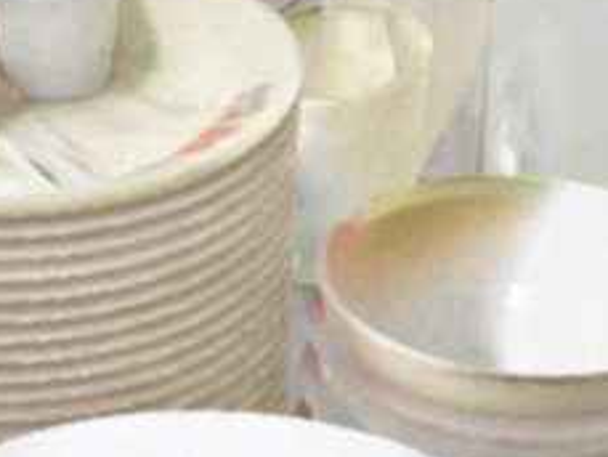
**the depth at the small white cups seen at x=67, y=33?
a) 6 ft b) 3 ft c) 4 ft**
a

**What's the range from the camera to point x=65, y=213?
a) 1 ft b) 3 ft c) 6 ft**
c

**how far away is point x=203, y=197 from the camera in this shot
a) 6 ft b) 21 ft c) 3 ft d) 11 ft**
a

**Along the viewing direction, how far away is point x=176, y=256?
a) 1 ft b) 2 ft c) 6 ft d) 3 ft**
c

